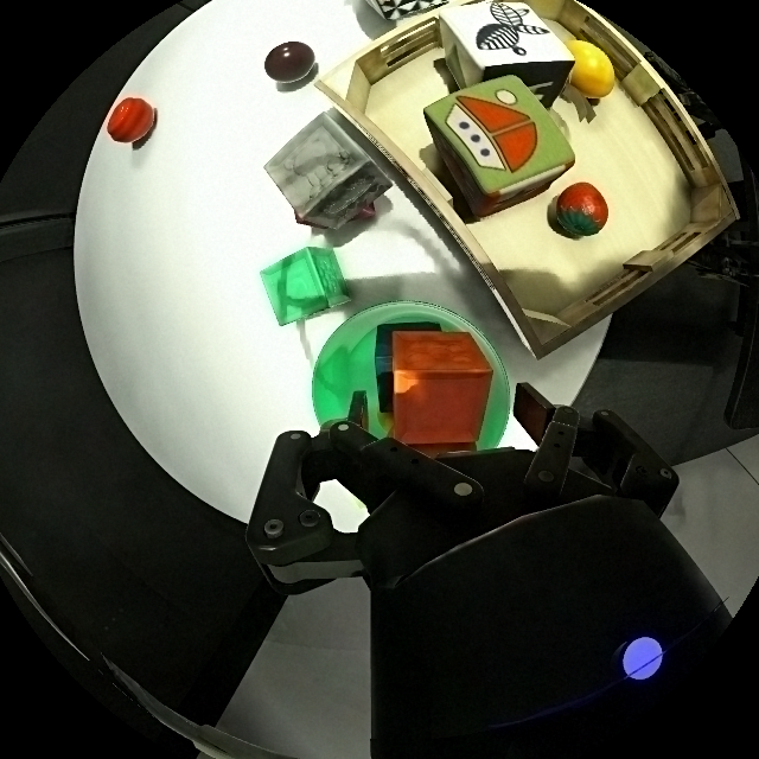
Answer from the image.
Going straight from the small red toy @ (581, 212) to the colourful picture block @ (483, 144) covers 9.3 cm.
Width-wise, the orange block @ (460, 381) comes in at 5.5 cm.
The small dark red toy @ (293, 61) sits 15.3 cm from the camera.
